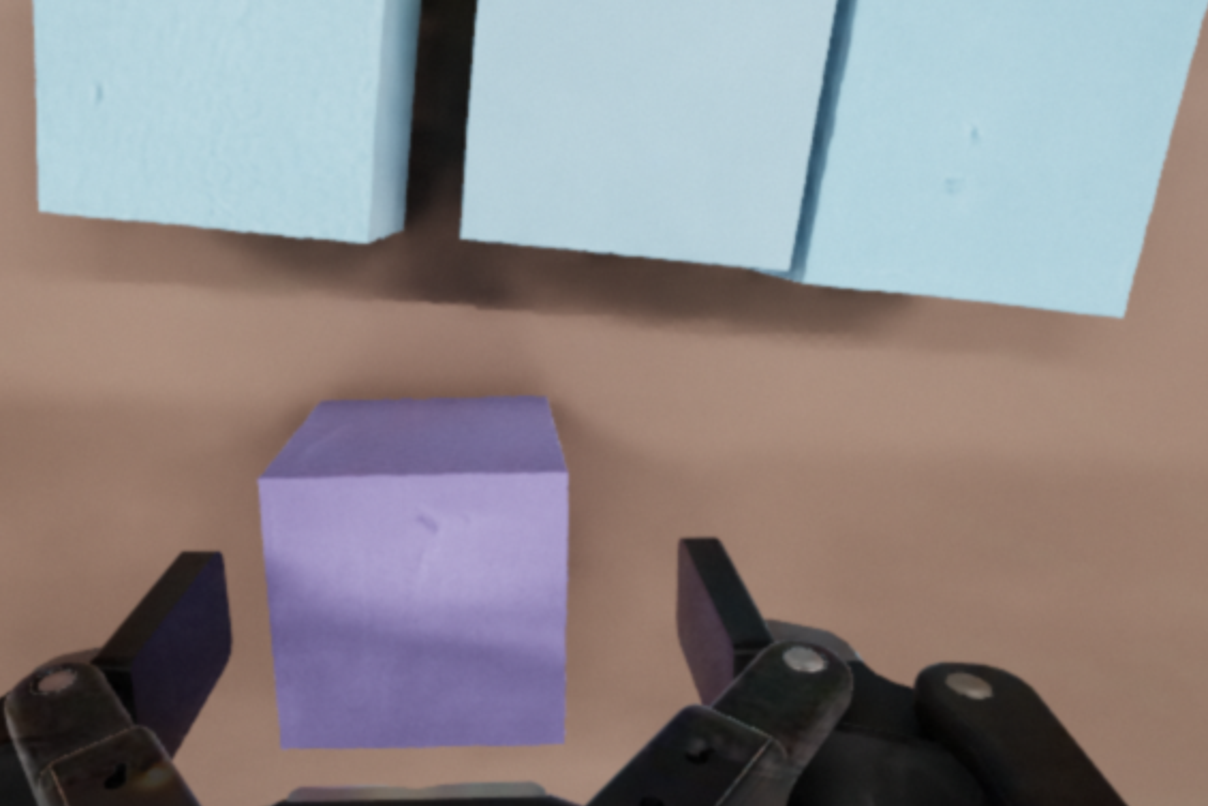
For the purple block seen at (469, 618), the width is 2 inches.
